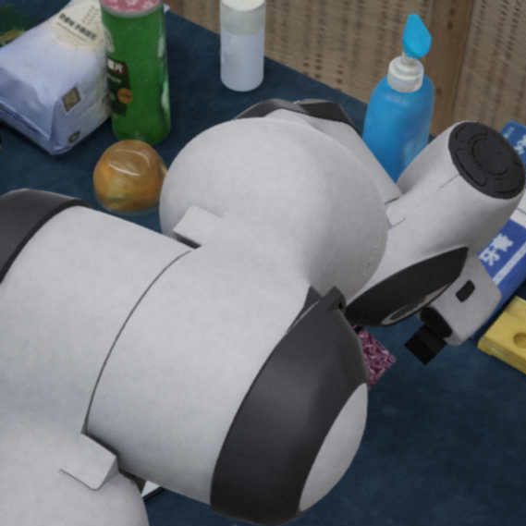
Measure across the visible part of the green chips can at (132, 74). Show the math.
True size ~ 6.6 cm
Endpoints: (107, 76), (167, 73)
Size in the image = sqrt((167 - 107)**2 + (76 - 73)**2) = 60 px
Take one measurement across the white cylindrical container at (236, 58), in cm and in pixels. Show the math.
True size ~ 5.0 cm
Endpoints: (221, 58), (263, 58)
Size in the image = 263 - 221 = 42 px
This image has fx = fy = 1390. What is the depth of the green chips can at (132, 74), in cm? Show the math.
Distance = focal length * true size / size in the image = 1390 * 6.6 / 60 = 152.9 cm
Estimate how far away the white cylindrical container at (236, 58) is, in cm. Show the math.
Distance = focal length * true size / size in the image = 1390 * 5.0 / 42 = 165.5 cm
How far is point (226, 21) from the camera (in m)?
1.60
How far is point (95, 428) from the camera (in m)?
0.63
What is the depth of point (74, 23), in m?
1.58
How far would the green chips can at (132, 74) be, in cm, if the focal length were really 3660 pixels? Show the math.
Distance = focal length * true size / size in the image = 3660 * 6.6 / 60 = 402.6 cm
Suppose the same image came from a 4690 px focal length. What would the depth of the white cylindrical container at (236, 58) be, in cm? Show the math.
Distance = focal length * true size / size in the image = 4690 * 5.0 / 42 = 558.3 cm
